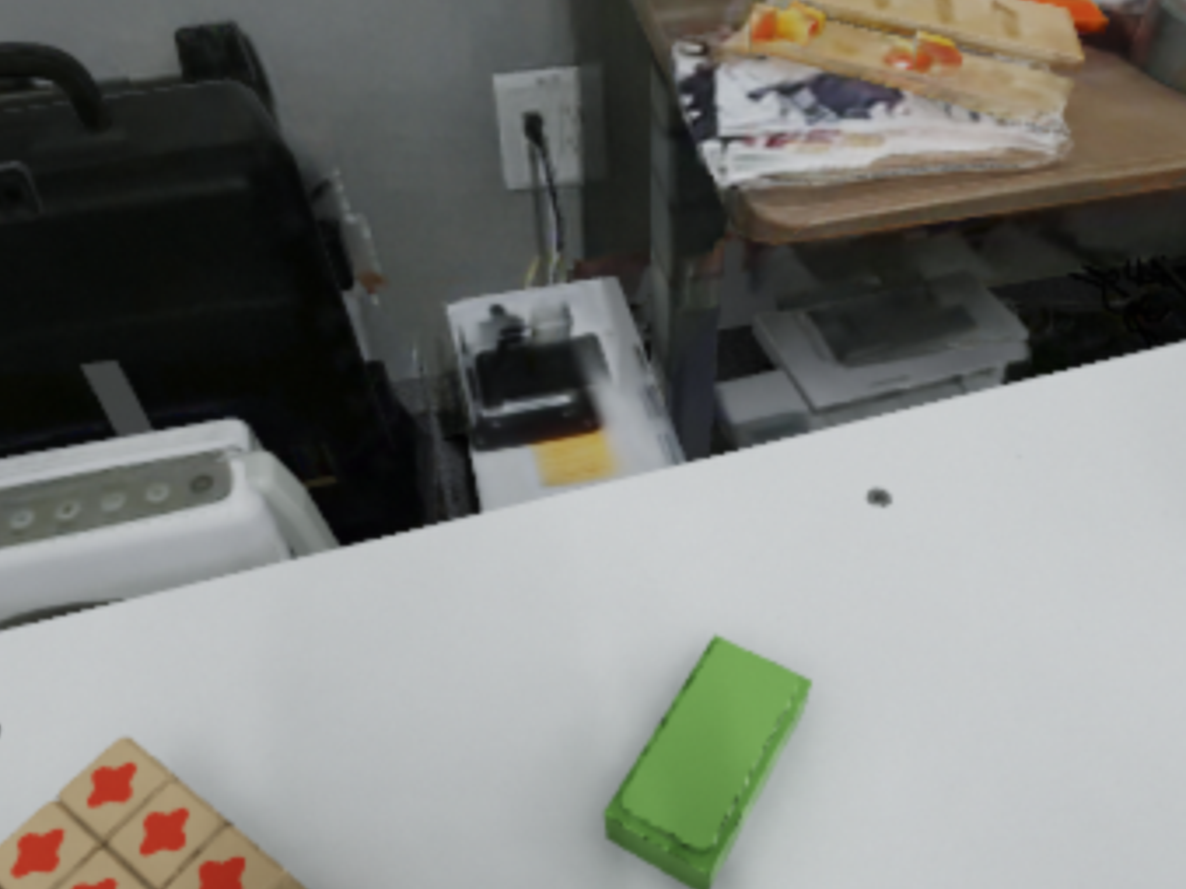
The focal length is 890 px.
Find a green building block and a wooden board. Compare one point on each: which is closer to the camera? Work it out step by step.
Green building block: pixel (704, 778), depth ≈ 23.2 cm
Wooden board: pixel (946, 71), depth ≈ 58.1 cm
Depths: 23.2 < 58.1
Closer: green building block
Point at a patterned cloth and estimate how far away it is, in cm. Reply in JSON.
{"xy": [872, 131], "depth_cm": 56.4}
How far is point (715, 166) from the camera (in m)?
0.554
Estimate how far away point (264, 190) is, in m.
0.842
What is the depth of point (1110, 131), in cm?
59.0
